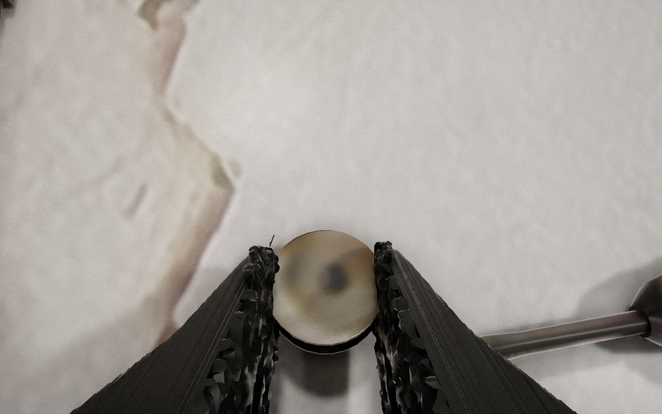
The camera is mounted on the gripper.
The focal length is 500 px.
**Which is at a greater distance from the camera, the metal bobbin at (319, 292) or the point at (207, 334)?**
It would be the metal bobbin at (319, 292).

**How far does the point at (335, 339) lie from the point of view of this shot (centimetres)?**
Around 9.3 centimetres.

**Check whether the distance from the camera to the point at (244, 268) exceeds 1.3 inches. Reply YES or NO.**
YES

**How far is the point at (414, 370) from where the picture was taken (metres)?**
Roughly 0.061 metres.

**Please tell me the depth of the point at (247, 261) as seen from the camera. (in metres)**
0.090 metres from the camera.

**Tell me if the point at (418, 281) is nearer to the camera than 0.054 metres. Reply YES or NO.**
NO

